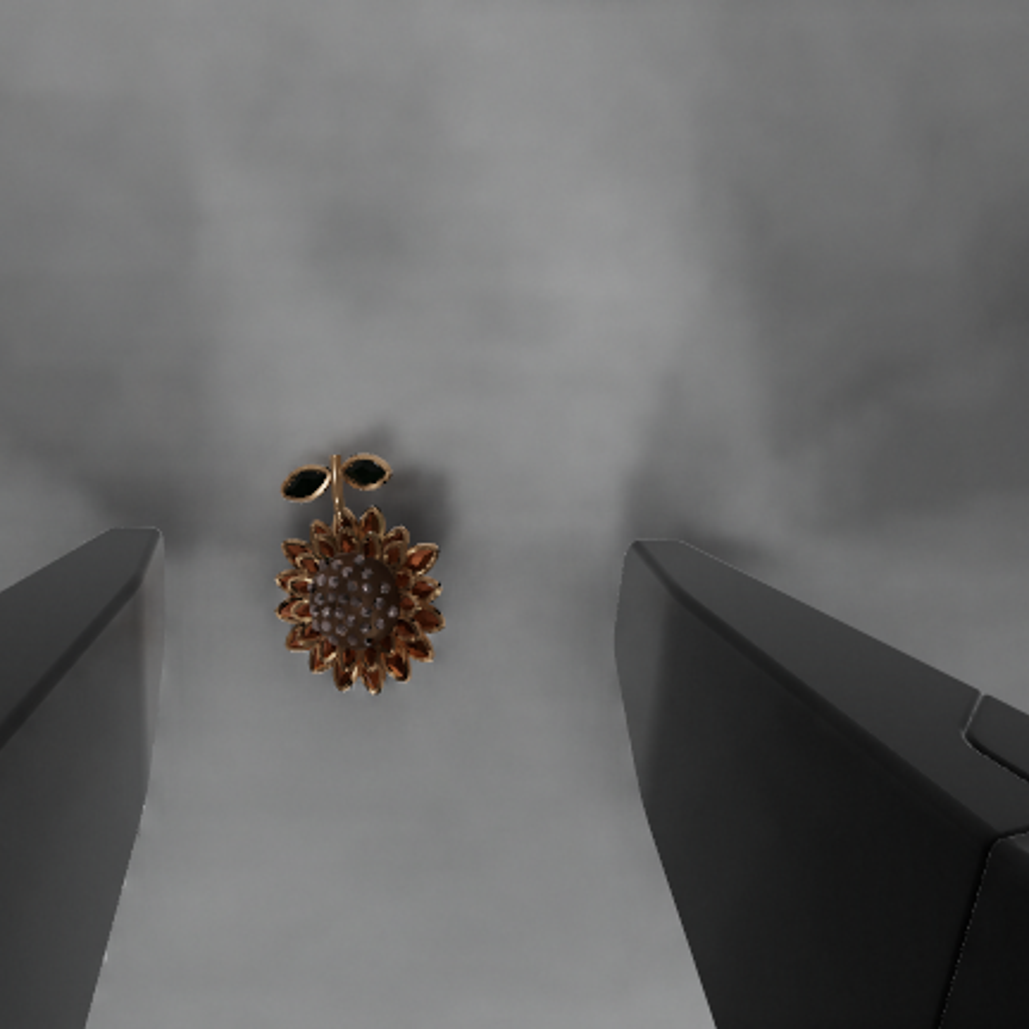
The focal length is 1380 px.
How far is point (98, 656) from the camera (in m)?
0.086
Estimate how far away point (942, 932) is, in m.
0.065
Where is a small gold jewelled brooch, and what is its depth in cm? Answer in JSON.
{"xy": [375, 594], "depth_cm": 11.0}
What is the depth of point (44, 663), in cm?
7.9
